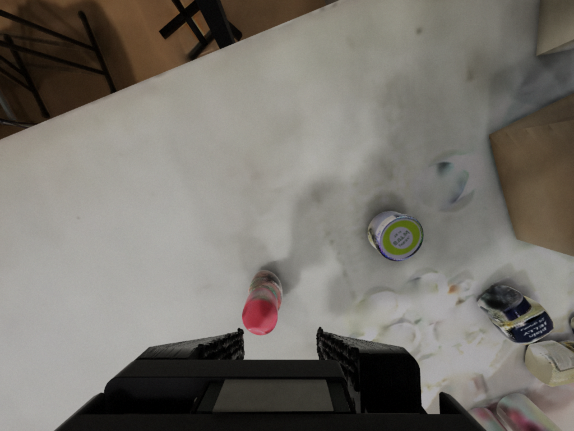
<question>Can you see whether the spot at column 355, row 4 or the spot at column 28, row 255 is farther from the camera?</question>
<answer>The spot at column 28, row 255.</answer>
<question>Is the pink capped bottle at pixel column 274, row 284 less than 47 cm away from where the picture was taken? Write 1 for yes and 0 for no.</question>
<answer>1</answer>
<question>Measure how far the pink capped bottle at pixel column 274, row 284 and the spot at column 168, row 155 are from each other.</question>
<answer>~14.9 cm.</answer>
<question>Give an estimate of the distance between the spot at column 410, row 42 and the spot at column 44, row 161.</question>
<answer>~33.0 cm.</answer>
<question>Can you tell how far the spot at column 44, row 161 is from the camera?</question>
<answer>~18.6 cm.</answer>
